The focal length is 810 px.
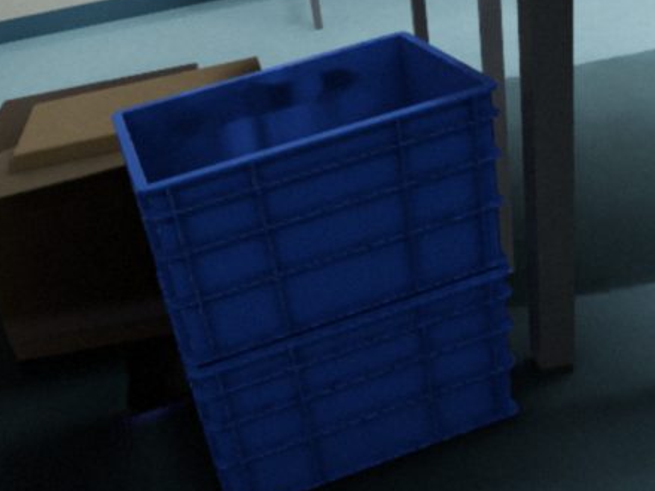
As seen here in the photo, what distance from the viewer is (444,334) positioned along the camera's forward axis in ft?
4.037

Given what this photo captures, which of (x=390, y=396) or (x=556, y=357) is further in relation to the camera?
(x=556, y=357)

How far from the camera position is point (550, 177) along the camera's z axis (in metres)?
1.213

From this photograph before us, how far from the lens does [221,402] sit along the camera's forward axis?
1.148m

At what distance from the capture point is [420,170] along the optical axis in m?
1.096

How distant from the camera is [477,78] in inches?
42.97

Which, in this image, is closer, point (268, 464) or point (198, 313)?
point (198, 313)

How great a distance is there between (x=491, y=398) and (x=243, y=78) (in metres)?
0.639

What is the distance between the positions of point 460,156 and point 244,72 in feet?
2.077

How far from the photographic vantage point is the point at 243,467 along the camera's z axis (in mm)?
1204

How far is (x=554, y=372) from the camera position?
1415 mm

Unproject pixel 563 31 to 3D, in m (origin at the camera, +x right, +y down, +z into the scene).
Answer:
(0.313, -0.285, 1.097)

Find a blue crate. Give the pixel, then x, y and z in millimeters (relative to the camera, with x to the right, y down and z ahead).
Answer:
(378,214), at (69, -42, 1107)

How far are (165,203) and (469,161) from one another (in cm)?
41.3

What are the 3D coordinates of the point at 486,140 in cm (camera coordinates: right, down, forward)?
(21.3, -14.2, 111.0)

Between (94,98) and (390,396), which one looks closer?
(390,396)

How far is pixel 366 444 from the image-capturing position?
4.213ft

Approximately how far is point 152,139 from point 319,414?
48.7 cm
